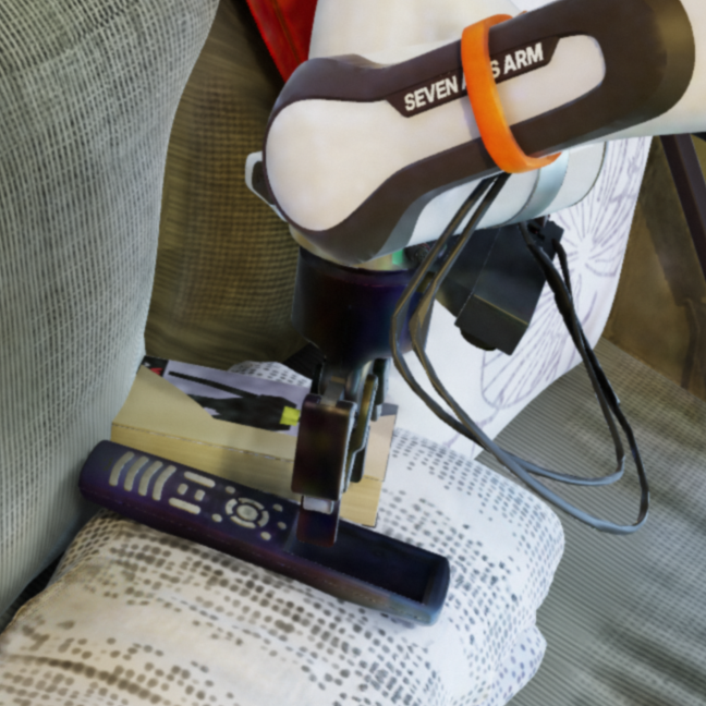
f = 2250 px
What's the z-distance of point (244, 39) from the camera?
1.51 m or so.

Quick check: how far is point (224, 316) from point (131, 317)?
0.24 m or so.

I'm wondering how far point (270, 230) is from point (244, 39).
About 0.15 m, straight-line.

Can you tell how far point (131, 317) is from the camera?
Looks like 1.38 m.

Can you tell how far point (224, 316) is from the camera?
1.61 m from the camera.

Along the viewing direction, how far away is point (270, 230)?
It's about 1.59 m away.

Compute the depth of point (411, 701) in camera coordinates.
It's 1.30 m away.

